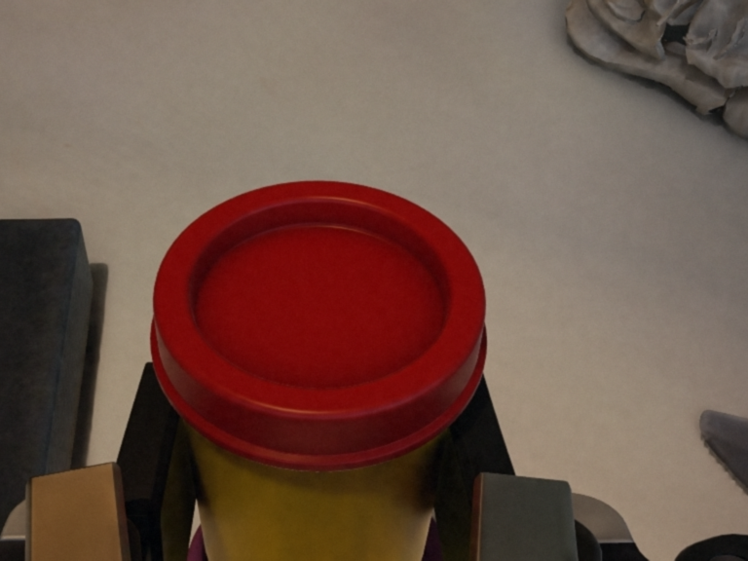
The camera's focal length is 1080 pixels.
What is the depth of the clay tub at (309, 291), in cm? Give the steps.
Actual size: about 4.1 cm
Opposite edges: (155, 370), (482, 370)
Apparent size = 482 - 155 = 327 px
Depth = focal length * actual size / apparent size = 1080 * 4.1 / 327 = 13.5 cm
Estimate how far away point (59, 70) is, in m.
0.394
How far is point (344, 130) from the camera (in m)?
0.370
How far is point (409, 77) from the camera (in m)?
0.392
